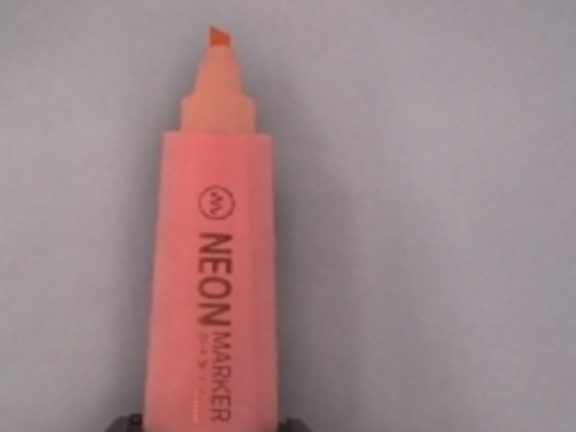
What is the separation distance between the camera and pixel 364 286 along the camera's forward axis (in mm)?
114

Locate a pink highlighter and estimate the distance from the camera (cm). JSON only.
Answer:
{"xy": [222, 372], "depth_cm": 8.4}

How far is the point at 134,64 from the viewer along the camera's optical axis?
0.403 ft

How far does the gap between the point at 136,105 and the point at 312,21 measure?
0.180ft

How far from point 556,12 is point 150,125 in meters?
0.119

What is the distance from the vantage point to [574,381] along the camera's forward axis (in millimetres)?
116

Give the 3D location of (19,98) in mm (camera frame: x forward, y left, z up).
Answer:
(113, 69, 30)

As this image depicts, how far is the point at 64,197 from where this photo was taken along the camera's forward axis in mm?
107

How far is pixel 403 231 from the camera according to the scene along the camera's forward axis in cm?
12.1

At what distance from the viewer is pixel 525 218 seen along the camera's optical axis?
0.128 meters

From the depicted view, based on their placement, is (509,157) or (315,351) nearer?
(315,351)

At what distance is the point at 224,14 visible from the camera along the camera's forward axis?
0.134 m

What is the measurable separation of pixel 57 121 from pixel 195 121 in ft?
0.126

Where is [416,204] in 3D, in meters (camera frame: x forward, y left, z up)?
(0.124, -0.029, 0.003)

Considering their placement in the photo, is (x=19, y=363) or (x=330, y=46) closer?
(x=19, y=363)

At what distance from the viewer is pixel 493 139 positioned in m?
0.134
